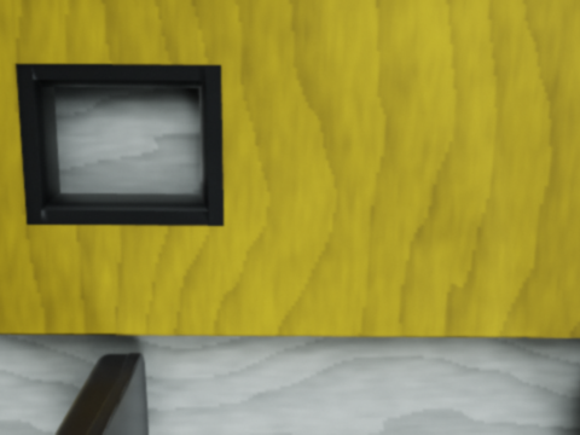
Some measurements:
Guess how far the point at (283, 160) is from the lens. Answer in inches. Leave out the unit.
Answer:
4.7
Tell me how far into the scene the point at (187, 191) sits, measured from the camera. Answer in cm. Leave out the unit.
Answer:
12.8
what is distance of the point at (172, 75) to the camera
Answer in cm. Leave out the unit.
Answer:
11.7
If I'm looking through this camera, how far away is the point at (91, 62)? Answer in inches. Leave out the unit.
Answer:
4.6
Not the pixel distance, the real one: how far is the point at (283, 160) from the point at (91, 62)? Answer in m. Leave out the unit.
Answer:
0.027
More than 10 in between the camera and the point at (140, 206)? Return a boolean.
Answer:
False
